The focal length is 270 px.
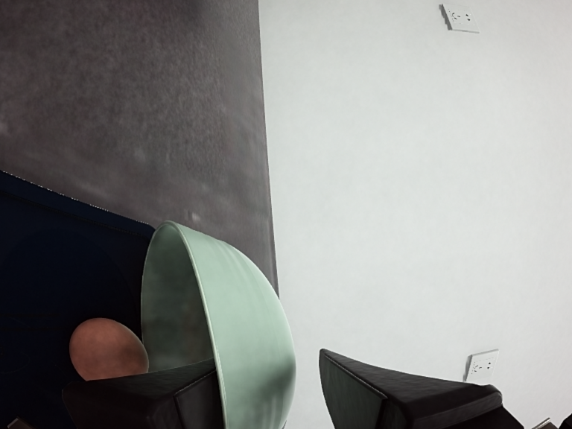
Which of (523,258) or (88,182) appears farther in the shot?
(523,258)

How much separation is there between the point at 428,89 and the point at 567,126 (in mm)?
441

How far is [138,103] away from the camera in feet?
0.601

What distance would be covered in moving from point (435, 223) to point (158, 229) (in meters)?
0.526

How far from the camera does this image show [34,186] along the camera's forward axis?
0.091 meters

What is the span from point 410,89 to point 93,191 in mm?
583

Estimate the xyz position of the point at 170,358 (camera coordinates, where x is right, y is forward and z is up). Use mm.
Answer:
(-84, 162, -105)

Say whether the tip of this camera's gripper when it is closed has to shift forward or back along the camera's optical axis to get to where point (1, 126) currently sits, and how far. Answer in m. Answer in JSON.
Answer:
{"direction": "back", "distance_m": 0.041}

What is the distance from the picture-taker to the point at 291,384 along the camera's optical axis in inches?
3.54

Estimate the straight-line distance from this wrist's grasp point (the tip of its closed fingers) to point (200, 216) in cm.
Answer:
20.1

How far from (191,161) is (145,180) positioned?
0.078 metres

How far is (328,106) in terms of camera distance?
0.529 m

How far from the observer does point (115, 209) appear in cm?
16.3

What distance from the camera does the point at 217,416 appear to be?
0.067m

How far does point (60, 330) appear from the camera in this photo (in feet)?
0.324

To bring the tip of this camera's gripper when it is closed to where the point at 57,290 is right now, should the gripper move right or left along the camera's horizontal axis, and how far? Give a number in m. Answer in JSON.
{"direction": "left", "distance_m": 0.123}

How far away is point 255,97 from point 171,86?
29.1 centimetres

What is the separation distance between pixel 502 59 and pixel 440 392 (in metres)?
0.754

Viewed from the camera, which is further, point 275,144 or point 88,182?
point 275,144

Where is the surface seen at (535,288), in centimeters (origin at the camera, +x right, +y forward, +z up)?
(61.9, 43.5, -18.4)

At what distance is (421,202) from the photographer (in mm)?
499

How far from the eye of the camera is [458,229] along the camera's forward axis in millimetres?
483

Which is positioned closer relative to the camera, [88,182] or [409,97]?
[88,182]

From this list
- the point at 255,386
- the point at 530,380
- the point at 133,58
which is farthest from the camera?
the point at 530,380

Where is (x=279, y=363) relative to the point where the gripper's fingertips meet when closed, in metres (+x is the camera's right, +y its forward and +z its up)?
(-0.001, -0.028, 0.012)

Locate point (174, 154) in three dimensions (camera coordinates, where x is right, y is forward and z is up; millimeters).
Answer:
(-108, 237, 58)

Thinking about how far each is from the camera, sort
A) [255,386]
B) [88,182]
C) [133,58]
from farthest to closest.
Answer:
[133,58], [88,182], [255,386]
